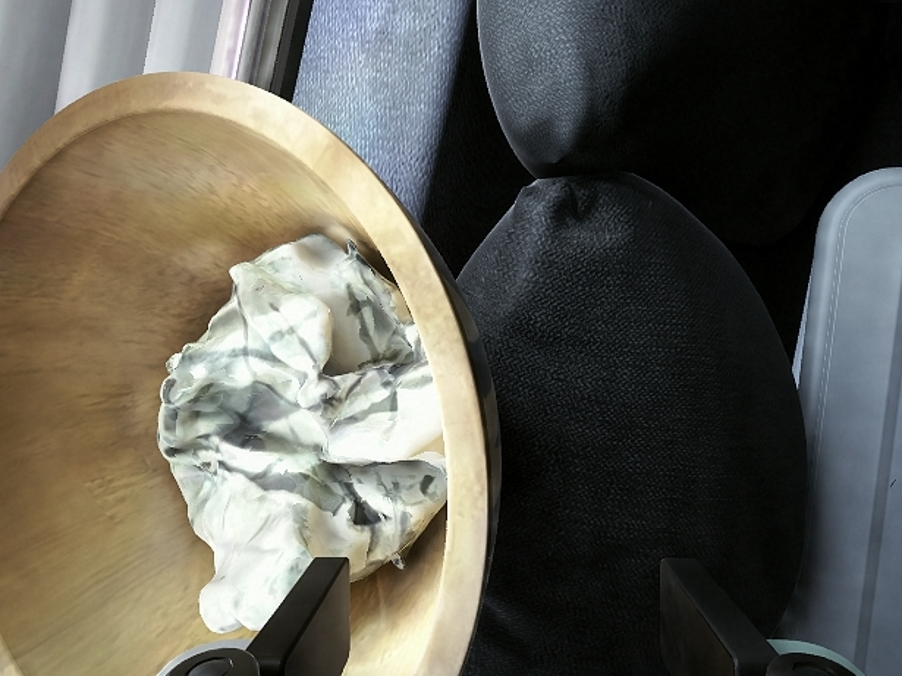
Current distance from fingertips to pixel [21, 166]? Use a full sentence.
The gap between the jaw tips and pixel [21, 166] is about 28.6 cm.
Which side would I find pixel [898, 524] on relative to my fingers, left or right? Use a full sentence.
The side of the gripper that pixel [898, 524] is on is the right.
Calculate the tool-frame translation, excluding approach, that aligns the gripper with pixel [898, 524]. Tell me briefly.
The gripper should go 29.5 cm right and 9.4 cm down.
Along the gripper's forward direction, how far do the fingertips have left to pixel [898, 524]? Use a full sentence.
The approach depth from the fingertips to pixel [898, 524] is about 29.2 cm.
